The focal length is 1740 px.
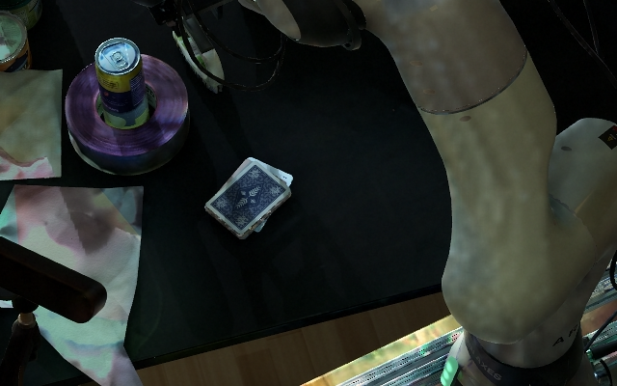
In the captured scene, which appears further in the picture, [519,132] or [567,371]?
[567,371]

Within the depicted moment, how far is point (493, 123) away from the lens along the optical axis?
1508 mm

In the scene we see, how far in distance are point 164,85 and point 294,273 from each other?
296 mm

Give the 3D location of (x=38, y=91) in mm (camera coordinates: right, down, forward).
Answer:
(-346, -130, 2228)

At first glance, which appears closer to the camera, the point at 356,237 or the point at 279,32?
the point at 356,237

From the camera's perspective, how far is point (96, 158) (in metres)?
2.156

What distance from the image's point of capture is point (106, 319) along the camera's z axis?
6.784 feet

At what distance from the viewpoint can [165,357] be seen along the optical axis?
6.762 ft

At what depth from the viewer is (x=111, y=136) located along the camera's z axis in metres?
2.150

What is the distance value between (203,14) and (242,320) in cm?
45.2

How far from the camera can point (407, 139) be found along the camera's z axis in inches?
86.86

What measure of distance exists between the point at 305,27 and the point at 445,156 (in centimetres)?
17.8

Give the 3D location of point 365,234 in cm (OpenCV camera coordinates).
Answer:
(7.0, 5.0, 213.7)

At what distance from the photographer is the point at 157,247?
212.5 centimetres

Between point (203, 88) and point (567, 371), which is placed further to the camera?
point (203, 88)

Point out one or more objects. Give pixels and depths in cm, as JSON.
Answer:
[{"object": "tin", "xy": [17, 64], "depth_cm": 220.9}]

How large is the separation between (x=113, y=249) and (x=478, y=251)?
67.9 centimetres

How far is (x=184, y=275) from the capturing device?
6.911ft
